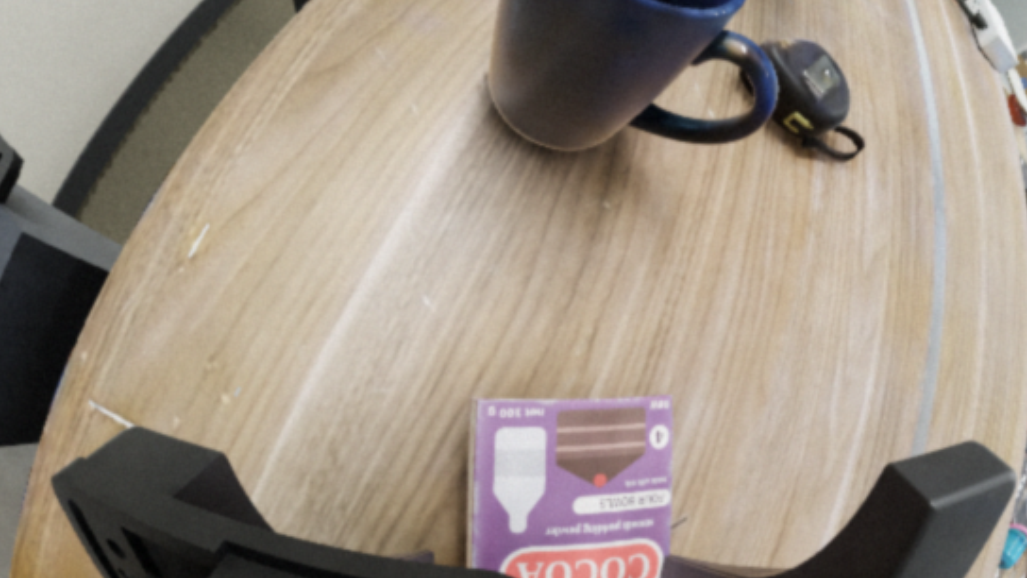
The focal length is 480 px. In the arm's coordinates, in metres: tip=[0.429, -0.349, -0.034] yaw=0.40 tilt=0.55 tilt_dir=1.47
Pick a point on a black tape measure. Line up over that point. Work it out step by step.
Black tape measure: pixel (801, 91)
Spot straight below the gripper: (538, 555)
Offset right in the image: about 0.151 m
Offset up in the image: about 0.215 m
Image right, in the arm's axes = (cos(yaw), sin(yaw)) = (cos(0.40), sin(0.40)) = (0.921, 0.389)
Image up, in the arm's axes = (-sin(yaw), cos(yaw)) = (-0.389, 0.921)
Move = offset right * image right + offset up * image up = 0.151 * (0.921, 0.389) + 0.215 * (-0.389, 0.921) = (0.055, 0.257) m
Goal = tip + move = (0.429, -0.349) + (0.055, 0.257) = (0.484, -0.092) m
Length of the move = sqrt(0.055^2 + 0.257^2) = 0.263 m
Already lined up (within 0.02 m)? 0.263 >= 0.02, so no
